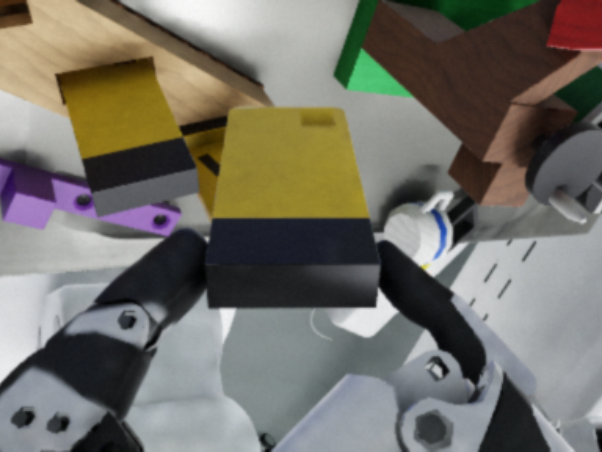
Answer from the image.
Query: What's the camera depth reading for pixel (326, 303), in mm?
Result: 138 millimeters
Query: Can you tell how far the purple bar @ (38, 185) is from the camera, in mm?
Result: 290 millimeters
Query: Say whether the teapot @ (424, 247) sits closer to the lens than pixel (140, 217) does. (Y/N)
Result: N
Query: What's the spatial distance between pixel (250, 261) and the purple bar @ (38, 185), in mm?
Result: 192 millimeters
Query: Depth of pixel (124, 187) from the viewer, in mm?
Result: 216 millimeters
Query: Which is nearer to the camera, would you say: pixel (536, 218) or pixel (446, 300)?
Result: Pixel (446, 300)
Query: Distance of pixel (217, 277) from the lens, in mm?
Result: 134 millimeters
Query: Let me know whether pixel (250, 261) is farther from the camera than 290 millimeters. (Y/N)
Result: N
